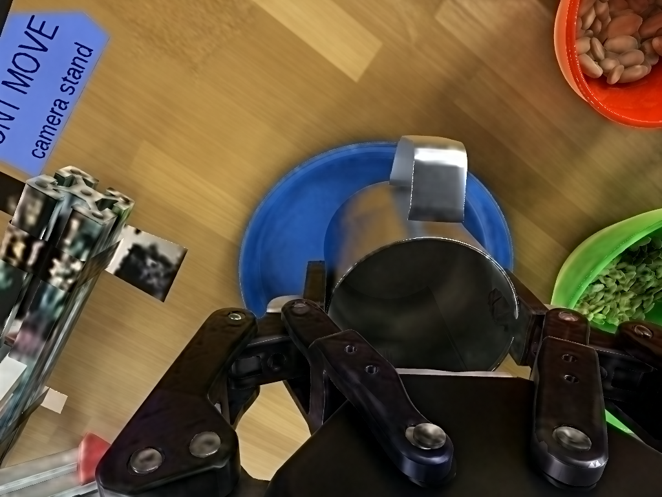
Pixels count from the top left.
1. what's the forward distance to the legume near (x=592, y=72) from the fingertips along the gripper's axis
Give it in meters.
Roughly 0.091 meters.
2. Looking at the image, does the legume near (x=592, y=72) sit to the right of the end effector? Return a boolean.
True
